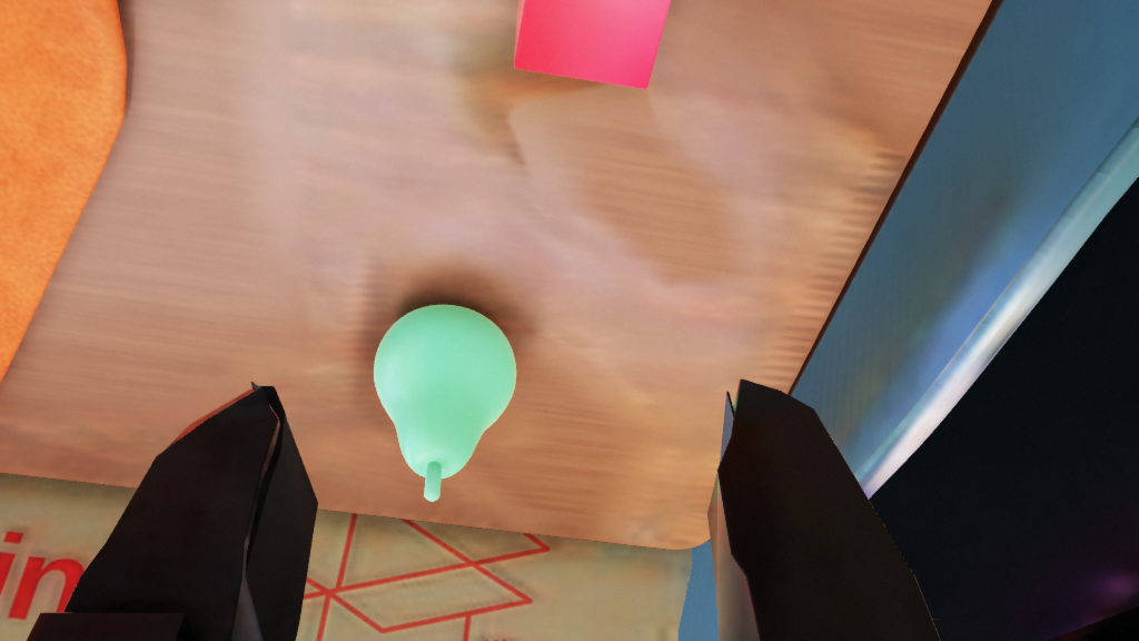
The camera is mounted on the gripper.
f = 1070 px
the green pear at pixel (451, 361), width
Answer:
4 centimeters
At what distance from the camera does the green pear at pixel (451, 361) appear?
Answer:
29 centimeters
